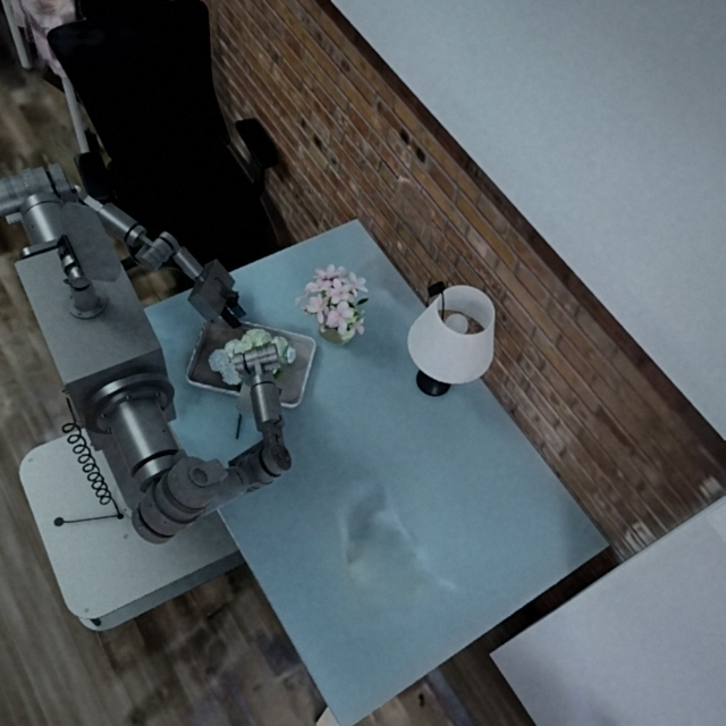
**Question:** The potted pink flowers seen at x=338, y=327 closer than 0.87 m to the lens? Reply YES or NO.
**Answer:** NO

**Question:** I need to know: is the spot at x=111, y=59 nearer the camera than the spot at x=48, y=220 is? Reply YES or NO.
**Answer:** NO

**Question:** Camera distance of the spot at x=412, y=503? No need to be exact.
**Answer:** 1.9 m

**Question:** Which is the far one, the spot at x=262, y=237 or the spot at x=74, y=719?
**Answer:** the spot at x=262, y=237

